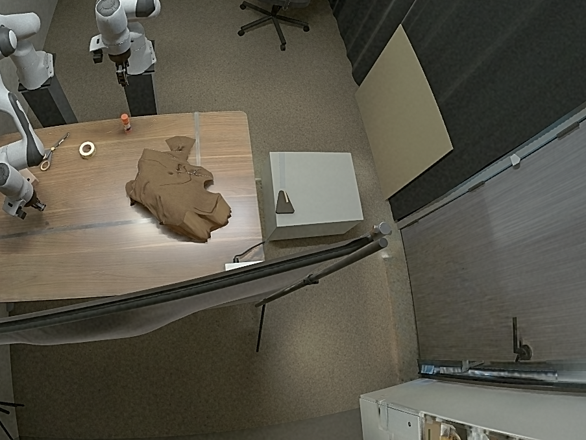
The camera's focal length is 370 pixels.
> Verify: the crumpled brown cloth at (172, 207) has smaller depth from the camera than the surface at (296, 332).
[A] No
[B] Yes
B
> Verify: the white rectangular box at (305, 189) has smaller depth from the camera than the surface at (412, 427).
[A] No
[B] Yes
A
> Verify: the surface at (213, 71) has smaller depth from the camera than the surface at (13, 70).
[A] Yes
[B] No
B
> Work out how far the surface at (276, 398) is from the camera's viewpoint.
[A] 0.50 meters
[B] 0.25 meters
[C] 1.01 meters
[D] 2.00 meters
D
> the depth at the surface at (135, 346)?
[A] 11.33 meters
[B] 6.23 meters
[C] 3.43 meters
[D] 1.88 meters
D
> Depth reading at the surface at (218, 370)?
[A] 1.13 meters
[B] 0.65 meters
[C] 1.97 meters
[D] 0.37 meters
C
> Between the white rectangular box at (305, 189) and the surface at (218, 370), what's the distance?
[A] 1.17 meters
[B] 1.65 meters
A
